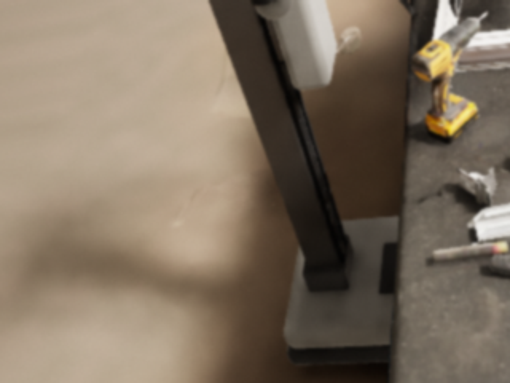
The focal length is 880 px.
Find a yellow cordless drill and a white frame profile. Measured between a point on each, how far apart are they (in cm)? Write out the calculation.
Yellow cordless drill: pixel (442, 114), depth ~ 182.1 cm
White frame profile: pixel (477, 56), depth ~ 198.4 cm
Gap in the image plane ~ 19.4 cm
Depth gap = 198.4 - 182.1 = 16.3 cm
Straight-line distance = sqrt(gap in the image plane**2 + depth gap**2) = sqrt(19.4**2 + 16.3**2) = 25.3 cm
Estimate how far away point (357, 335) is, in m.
2.528
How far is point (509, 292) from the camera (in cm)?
156.8
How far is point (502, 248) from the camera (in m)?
1.615
